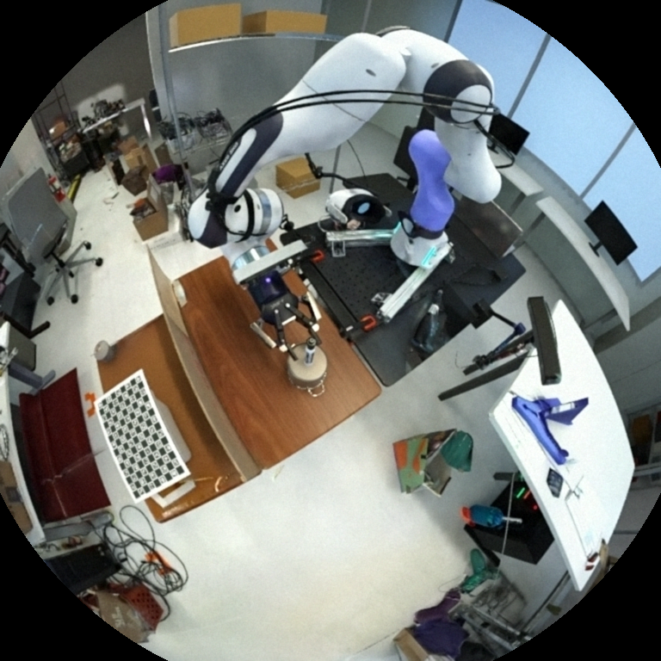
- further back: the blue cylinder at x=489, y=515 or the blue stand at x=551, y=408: The blue cylinder
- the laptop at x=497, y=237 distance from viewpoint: 87.8 cm
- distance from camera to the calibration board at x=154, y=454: 46.0 cm
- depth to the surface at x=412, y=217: 64.3 cm
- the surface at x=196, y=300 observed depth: 64.4 cm
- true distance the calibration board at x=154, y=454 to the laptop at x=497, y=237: 140.9 cm
